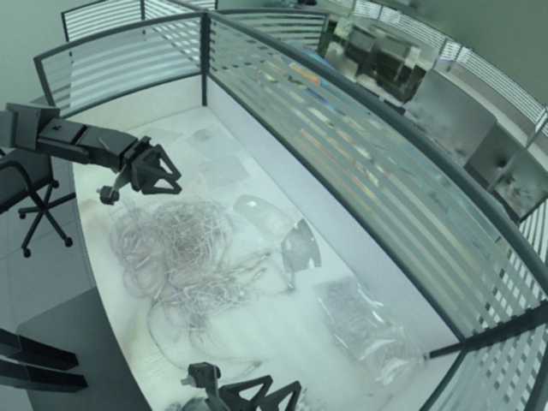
Could you estimate how far the spot at pixel x=105, y=119 is from the camera? -> Approx. 66.7 centimeters
What's the distance from my viewpoint to the empty clear bag at pixel x=232, y=174? -> Approx. 68.6 centimeters
Which is farther from the spot the photo was taken from, the spot at pixel x=208, y=94 or the spot at pixel x=330, y=387? -> The spot at pixel x=208, y=94
closer to camera: the spot at pixel x=262, y=401 or the spot at pixel x=331, y=378? -> The spot at pixel x=262, y=401
Along the viewing direction, how far away is the filled clear bag at pixel x=364, y=330? -> Approx. 41.9 centimeters
What depth would a depth sensor at the camera report for the spot at pixel x=3, y=276? -> Approx. 96.0 centimeters
